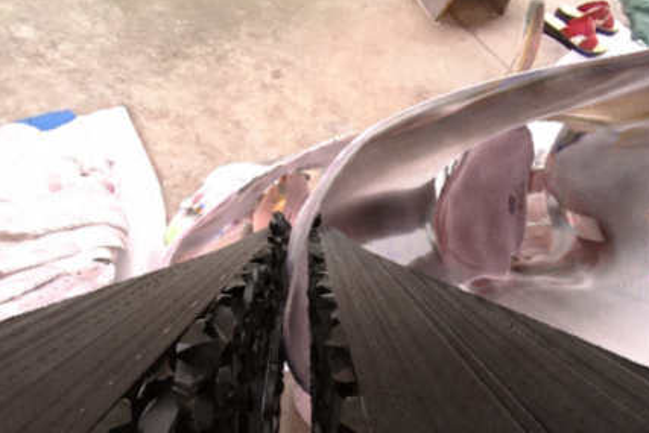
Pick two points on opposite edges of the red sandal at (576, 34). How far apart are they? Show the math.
Real size ≈ 11.0 cm
Opposite edges: (575, 51), (578, 17)
Apparent size = √((578 − 575)² + (51 − 17)²) = 34 px
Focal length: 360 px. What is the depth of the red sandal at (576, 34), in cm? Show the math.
Distance from the camera = focal length × real size / apparent size = 360 × 11.0 / 34 = 116.5 cm
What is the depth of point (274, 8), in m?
1.036
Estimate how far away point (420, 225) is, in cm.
13.3
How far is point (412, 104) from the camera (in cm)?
93.9
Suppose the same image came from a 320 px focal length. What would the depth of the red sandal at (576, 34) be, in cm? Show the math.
Distance from the camera = focal length × real size / apparent size = 320 × 11.0 / 34 = 103.5 cm
